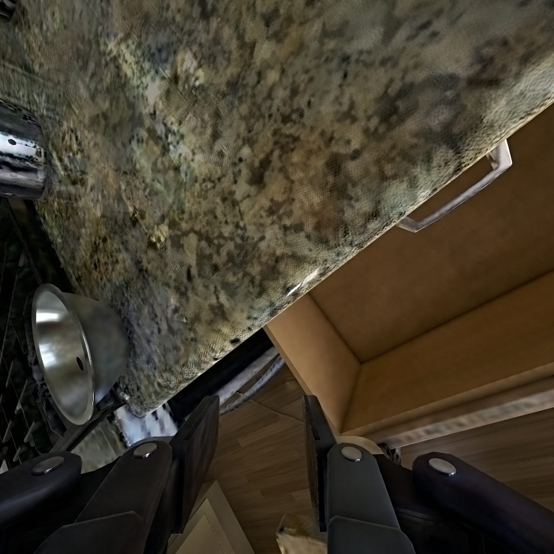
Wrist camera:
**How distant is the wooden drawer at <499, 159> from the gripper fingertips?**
~0.230 meters

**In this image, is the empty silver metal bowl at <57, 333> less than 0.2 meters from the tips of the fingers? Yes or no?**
No

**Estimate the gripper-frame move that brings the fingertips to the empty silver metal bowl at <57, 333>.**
Left: 0.250 meters, up: 0.019 meters, forward: 0.155 meters

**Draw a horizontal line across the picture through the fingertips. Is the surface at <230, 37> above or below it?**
Above

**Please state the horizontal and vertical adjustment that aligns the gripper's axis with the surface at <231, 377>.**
Left: 0.074 meters, down: 0.073 meters

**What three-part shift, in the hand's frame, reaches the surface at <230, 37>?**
Left: 0.022 meters, up: 0.214 meters, forward: 0.007 meters

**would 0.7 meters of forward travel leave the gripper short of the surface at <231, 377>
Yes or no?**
No

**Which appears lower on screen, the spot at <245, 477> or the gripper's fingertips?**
The spot at <245, 477>

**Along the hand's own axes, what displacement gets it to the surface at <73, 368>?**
Left: 0.234 meters, down: 0.022 meters, forward: 0.163 meters

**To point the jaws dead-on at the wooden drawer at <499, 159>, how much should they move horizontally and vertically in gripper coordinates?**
Right: 0.167 meters, up: 0.154 meters

